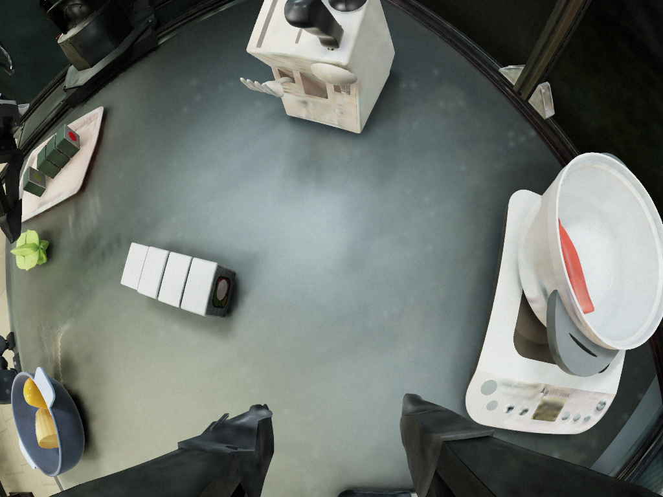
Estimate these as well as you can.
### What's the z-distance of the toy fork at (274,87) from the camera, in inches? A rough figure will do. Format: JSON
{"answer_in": 7}

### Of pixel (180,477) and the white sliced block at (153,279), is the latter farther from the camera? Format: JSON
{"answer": true}

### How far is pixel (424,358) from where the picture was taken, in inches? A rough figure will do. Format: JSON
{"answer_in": 8}

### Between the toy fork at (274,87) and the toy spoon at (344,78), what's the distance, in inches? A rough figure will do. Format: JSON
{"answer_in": 2}

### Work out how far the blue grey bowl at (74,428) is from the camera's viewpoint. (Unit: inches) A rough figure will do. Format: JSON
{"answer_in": 7}

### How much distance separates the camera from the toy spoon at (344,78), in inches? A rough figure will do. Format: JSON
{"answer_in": 6}

